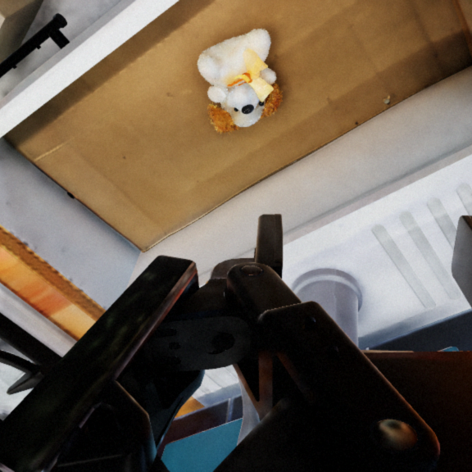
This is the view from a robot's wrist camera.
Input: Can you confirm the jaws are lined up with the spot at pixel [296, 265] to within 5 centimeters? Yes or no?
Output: no
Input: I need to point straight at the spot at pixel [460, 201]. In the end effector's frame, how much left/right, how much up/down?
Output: You'd move 8 centimeters right and 4 centimeters down.
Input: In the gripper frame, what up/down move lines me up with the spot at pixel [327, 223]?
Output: It's 5 centimeters down.
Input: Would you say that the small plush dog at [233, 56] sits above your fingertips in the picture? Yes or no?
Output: Yes.
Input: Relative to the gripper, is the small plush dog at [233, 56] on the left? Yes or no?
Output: yes
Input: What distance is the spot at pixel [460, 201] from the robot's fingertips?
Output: The spot at pixel [460, 201] is 15 centimeters away.
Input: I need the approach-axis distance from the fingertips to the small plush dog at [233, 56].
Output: Around 18 centimeters forward.
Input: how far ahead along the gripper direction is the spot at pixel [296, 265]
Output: Approx. 14 centimeters.
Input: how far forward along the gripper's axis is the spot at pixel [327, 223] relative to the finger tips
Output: The spot at pixel [327, 223]: 13 centimeters.
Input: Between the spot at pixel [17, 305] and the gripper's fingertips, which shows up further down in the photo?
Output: In the photo, the spot at pixel [17, 305] appears further down.
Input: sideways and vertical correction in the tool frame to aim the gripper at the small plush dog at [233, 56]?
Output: You'd move 6 centimeters left and 4 centimeters up.
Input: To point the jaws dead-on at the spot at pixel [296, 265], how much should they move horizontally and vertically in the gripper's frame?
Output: Shift 2 centimeters left and 9 centimeters down.
